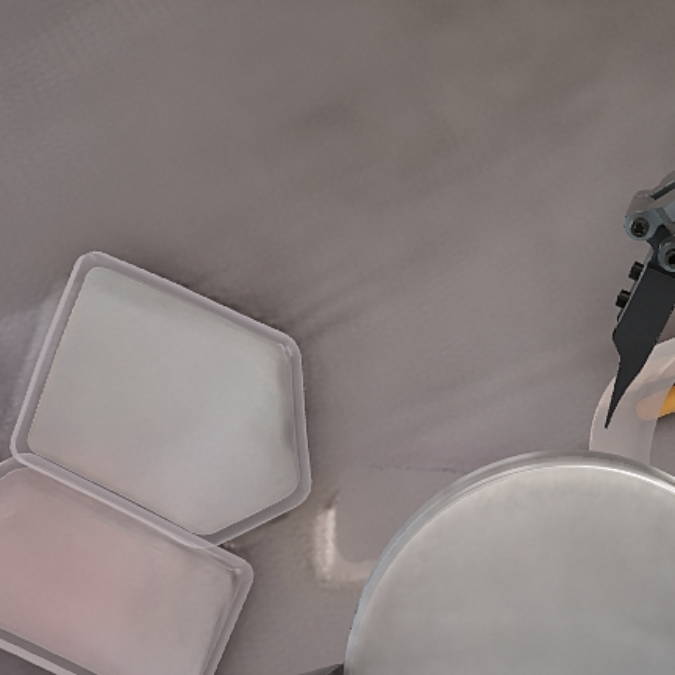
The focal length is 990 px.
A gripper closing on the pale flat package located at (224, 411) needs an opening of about 109 mm.
